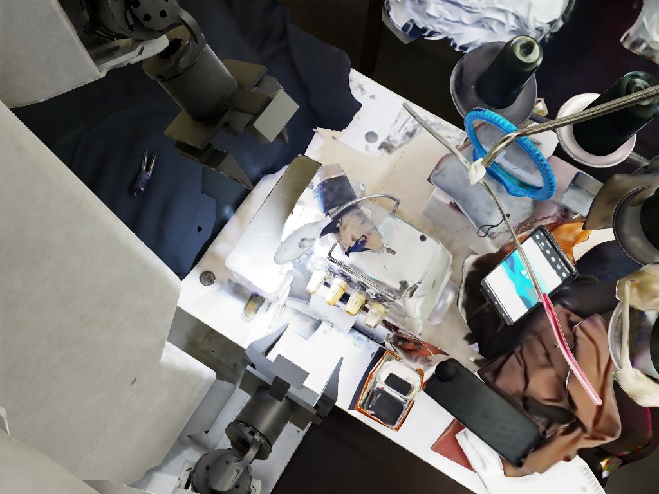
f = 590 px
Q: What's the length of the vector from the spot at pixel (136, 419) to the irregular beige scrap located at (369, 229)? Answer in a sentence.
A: The spot at pixel (136, 419) and the irregular beige scrap located at (369, 229) are 0.33 m apart.
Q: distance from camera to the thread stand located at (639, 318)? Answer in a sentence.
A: From the look of it, the thread stand located at (639, 318) is 0.63 m from the camera.
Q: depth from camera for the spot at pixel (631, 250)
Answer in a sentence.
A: From the look of it, the spot at pixel (631, 250) is 0.65 m from the camera.
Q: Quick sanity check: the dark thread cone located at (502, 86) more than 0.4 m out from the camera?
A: yep
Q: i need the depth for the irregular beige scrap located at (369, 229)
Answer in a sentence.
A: The depth of the irregular beige scrap located at (369, 229) is 0.71 m.
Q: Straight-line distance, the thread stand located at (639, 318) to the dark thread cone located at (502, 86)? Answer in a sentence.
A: A straight line from the thread stand located at (639, 318) to the dark thread cone located at (502, 86) would be 0.29 m long.
